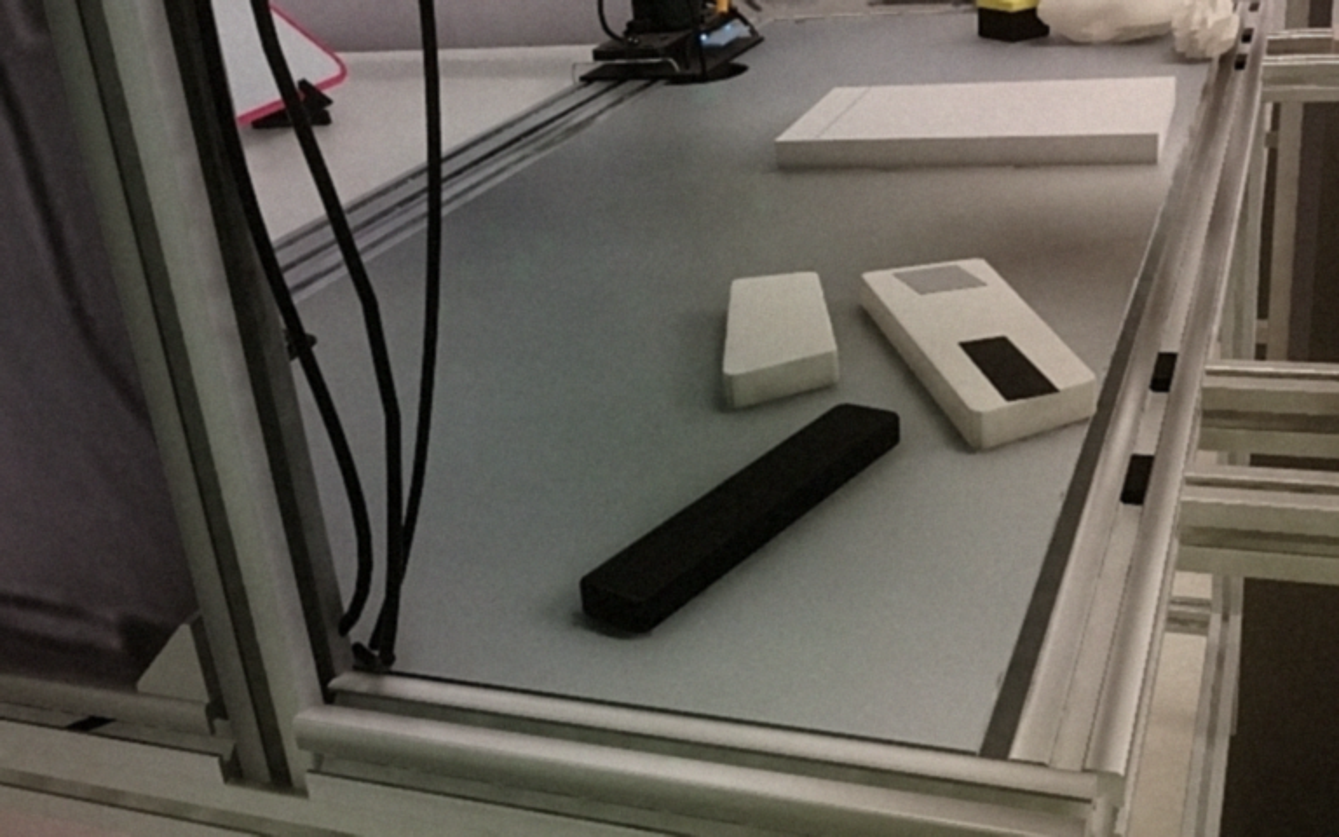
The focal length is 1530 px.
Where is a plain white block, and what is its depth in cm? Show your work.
Position in the image: (801, 349)
Edge pixels: (725, 344), (833, 333)
Span in the image = √((833 - 725)² + (344 - 333)²) = 109 px
Physical span ≈ 4.6 cm
Distance = focal length · physical span / span in the image = 1530 · 4.6 / 109 = 64.6 cm
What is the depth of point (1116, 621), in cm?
45.5
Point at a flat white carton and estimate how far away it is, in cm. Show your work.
Position in the image: (945, 121)
Edge pixels: (791, 125), (1169, 120)
Span in the image = √((1169 - 791)² + (125 - 120)²) = 378 px
Physical span ≈ 23.6 cm
Distance = focal length · physical span / span in the image = 1530 · 23.6 / 378 = 95.5 cm
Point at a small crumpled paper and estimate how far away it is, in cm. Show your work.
Position in the image: (1202, 21)
Edge pixels: (1171, 29), (1237, 29)
Span in the image = 1237 - 1171 = 66 px
Physical span ≈ 4.8 cm
Distance = focal length · physical span / span in the image = 1530 · 4.8 / 66 = 111.3 cm
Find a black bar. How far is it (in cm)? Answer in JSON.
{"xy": [733, 515], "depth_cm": 51.6}
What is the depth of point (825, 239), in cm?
83.4
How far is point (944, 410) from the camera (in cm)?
60.4
